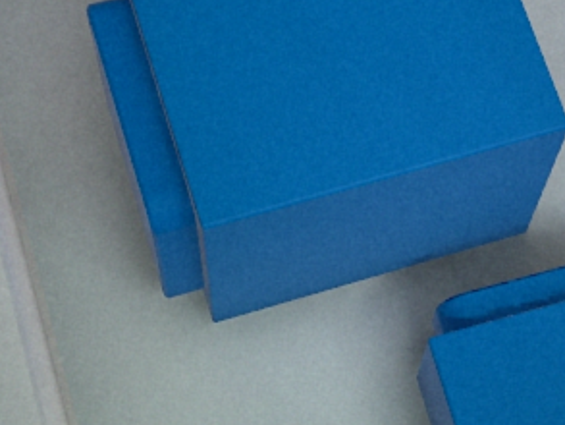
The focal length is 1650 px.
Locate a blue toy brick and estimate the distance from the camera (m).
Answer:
[361,28], 0.169 m

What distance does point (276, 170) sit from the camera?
6.44 inches

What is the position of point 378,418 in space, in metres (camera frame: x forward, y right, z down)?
(0.188, 0.011, 0.023)

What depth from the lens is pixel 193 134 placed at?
16.5 cm

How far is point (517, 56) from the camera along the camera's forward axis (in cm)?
16.8

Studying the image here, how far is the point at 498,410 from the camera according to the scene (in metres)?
0.171

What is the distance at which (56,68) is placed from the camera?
0.203 m

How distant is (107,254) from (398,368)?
0.036m

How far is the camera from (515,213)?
0.187 meters

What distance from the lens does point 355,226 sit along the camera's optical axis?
17.5 centimetres

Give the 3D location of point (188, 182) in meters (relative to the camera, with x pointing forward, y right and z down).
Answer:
(0.163, -0.009, -0.003)

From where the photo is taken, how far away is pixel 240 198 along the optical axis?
0.533ft

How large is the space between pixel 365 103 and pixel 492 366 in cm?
3.1
